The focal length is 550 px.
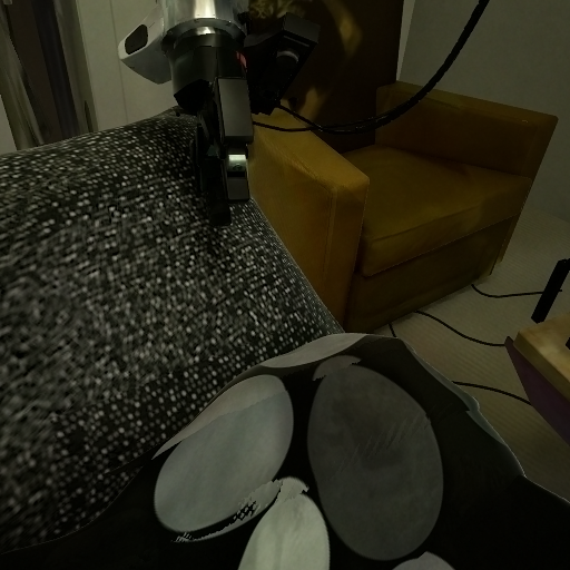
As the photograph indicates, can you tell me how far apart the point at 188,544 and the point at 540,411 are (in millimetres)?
562

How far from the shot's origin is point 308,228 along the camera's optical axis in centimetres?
144.4

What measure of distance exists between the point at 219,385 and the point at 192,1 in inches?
14.33

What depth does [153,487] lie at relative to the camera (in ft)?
1.340

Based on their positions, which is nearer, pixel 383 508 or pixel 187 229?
pixel 383 508

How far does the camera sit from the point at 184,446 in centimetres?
43.3

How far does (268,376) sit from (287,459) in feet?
0.271

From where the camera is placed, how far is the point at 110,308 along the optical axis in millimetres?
511

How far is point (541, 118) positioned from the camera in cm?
162.4

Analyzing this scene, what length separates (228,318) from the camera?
0.568 meters

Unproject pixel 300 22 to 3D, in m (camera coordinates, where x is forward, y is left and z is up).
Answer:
(0.523, -0.014, 0.251)

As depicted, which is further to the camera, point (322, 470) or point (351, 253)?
point (351, 253)

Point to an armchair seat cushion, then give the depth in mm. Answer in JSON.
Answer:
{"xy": [422, 217], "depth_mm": 1509}

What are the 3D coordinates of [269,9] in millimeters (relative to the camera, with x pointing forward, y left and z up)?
(1387, 38, 698)

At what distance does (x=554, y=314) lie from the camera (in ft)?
6.196

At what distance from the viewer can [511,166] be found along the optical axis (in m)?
1.697

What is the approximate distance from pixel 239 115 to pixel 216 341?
0.723 feet

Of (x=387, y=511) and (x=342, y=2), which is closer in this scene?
(x=387, y=511)
